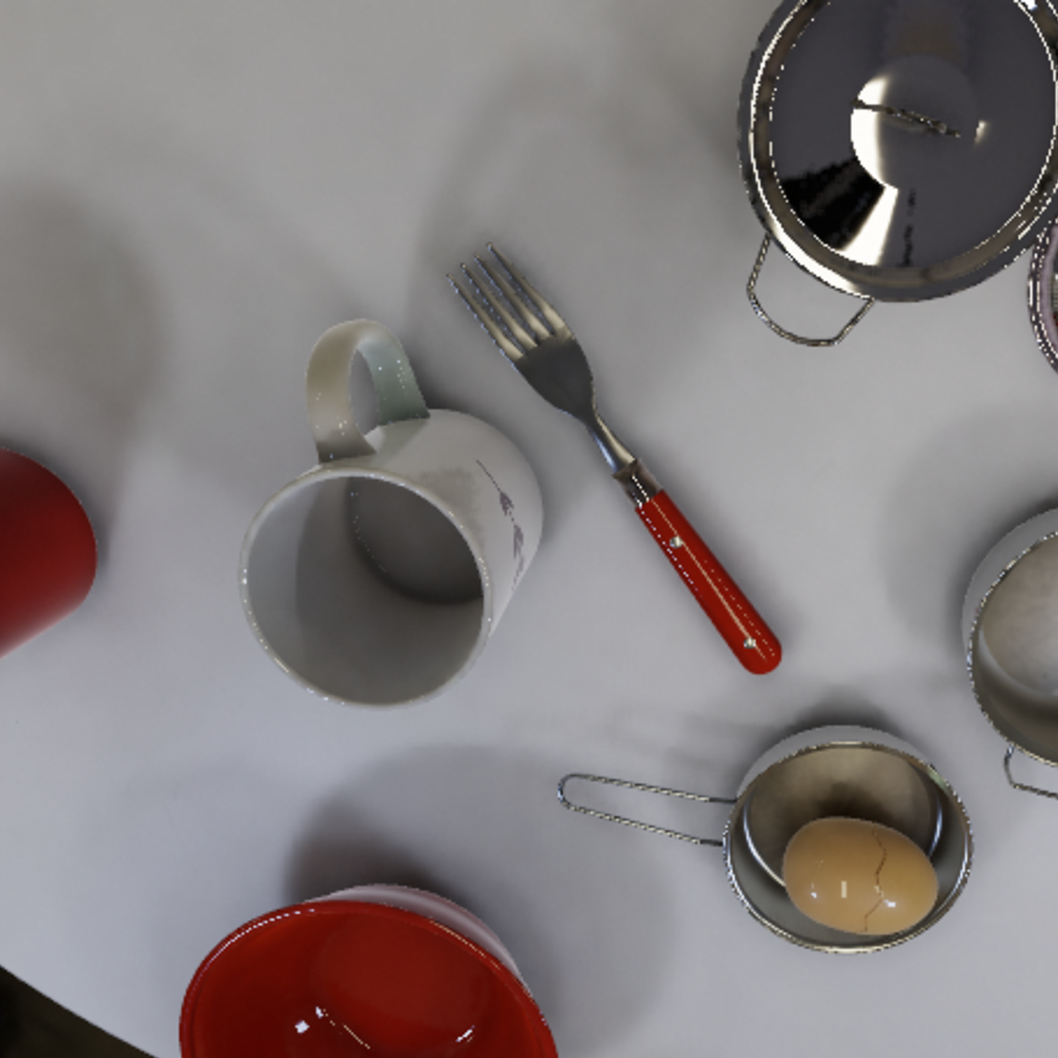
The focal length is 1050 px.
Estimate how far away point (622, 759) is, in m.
0.45
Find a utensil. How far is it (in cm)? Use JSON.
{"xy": [747, 633], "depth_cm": 41.0}
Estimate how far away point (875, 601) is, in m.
0.41
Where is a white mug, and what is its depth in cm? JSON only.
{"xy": [373, 522], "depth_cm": 41.6}
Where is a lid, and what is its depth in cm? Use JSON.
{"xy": [880, 140], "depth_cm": 30.0}
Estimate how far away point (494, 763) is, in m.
0.45
